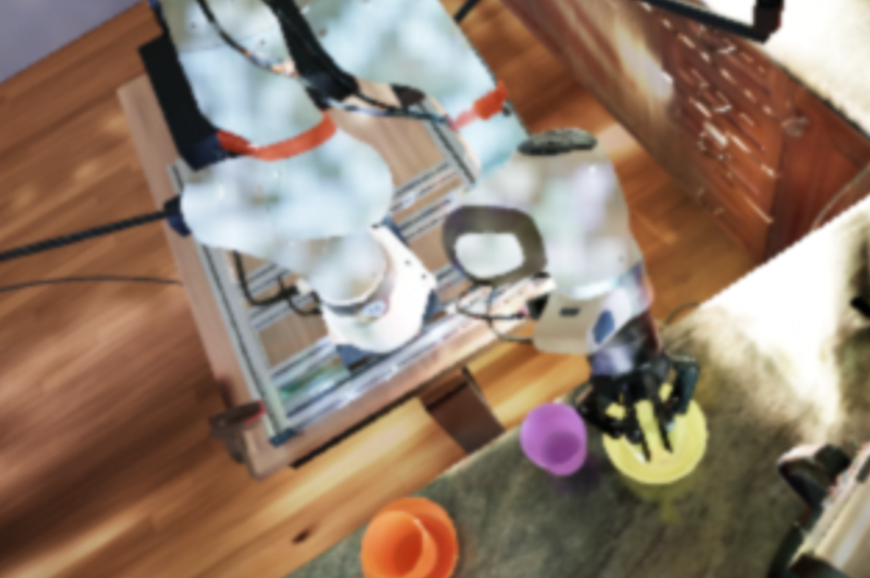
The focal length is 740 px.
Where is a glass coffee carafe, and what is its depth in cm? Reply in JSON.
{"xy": [807, 462], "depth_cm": 70.1}
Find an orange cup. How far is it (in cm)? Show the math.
Pixel: (409, 548)
Opposite edges: (361, 546), (436, 546)
Span in pixels = 436 - 361 = 75 px
Physical span ≈ 8.8 cm
Depth = focal length * physical span / span in pixels = 740 * 8.8 / 75 = 86.8 cm
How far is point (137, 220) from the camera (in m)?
1.27
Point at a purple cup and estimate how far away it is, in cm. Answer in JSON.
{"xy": [560, 446], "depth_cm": 94.2}
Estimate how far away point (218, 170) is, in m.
0.86
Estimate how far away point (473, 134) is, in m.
0.77
